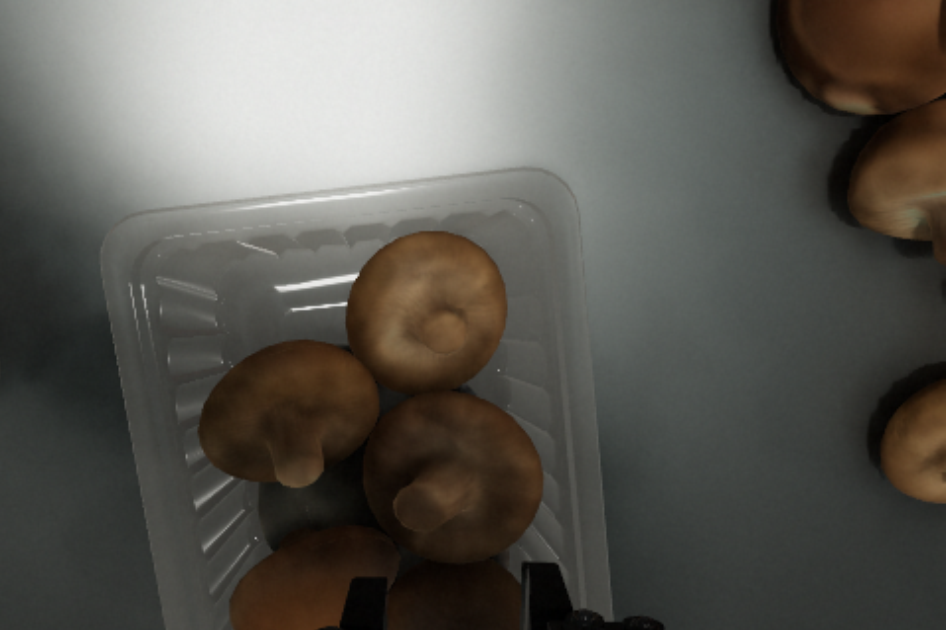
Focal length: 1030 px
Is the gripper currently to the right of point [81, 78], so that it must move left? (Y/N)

Y

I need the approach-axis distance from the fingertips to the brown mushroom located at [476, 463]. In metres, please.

The fingertips would come level with the brown mushroom located at [476, 463] after a forward move of 0.073 metres.

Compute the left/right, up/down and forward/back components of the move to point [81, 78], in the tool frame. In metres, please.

Measured from the fingertips in the tool frame, point [81, 78] lies 0.101 metres left, 0.105 metres up and 0.098 metres forward.

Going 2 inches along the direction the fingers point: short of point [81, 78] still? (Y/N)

Y

